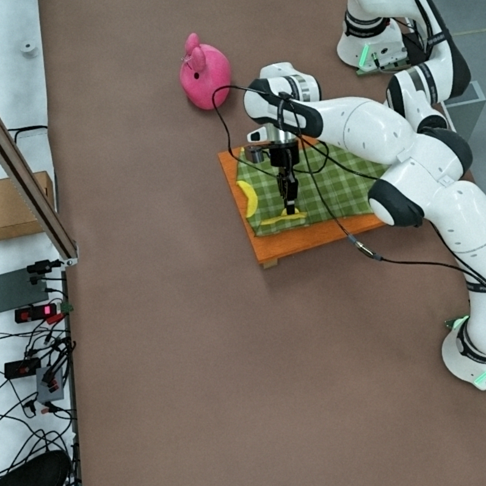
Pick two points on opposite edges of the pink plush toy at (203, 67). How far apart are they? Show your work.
Physical size ≈ 16.0 cm
Opposite edges: (186, 94), (216, 49)
Size in the image = √((216 - 186)² + (94 - 49)²) = 54 px
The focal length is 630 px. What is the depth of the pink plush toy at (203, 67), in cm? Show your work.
Distance from the camera = focal length · physical size / size in the image = 630 · 16.0 / 54 = 186.7 cm
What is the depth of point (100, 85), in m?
2.023
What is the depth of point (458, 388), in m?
1.552
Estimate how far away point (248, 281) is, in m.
1.700
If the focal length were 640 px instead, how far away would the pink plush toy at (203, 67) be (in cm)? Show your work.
Distance from the camera = focal length · physical size / size in the image = 640 · 16.0 / 54 = 189.6 cm
